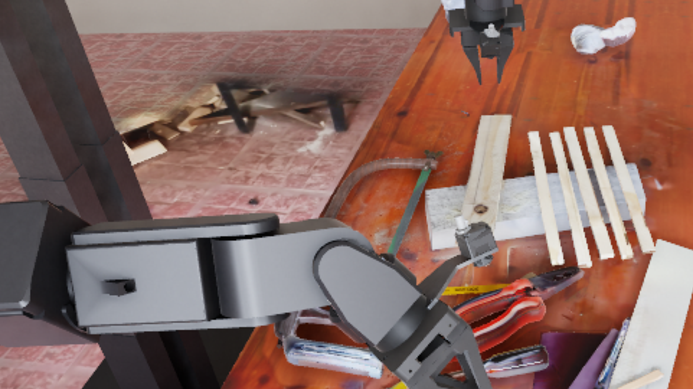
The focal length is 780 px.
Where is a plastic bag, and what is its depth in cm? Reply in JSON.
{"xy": [600, 36], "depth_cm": 143.6}
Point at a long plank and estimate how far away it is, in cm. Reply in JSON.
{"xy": [657, 333], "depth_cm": 85.8}
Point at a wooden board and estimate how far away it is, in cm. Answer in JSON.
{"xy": [487, 190], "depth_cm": 104.7}
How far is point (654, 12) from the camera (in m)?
1.587
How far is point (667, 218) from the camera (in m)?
1.045
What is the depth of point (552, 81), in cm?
137.3
